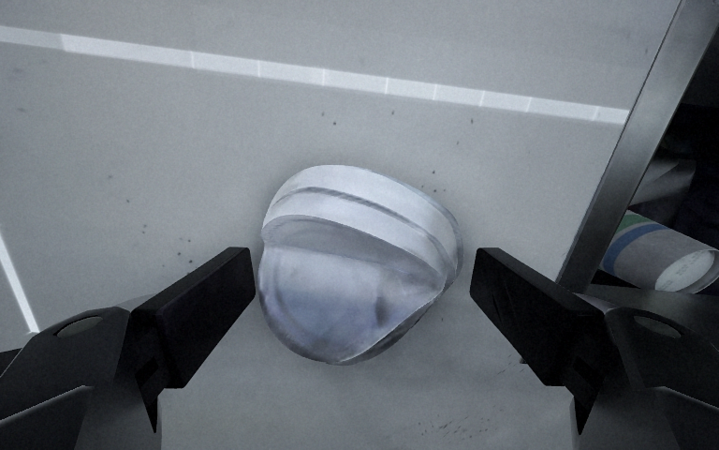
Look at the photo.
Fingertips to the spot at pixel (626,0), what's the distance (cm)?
13.5 cm
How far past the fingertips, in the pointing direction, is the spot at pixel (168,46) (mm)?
7 mm
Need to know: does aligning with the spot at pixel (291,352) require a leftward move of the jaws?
yes
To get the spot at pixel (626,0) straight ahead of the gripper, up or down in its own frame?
up
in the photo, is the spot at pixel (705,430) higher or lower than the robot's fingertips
lower
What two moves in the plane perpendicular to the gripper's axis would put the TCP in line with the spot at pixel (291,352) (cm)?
left: 4.1 cm, then down: 6.5 cm
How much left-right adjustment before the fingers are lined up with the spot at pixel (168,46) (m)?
left: 0.073 m
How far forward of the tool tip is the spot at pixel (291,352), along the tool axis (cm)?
0.9 cm
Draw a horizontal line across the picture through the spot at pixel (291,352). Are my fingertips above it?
yes
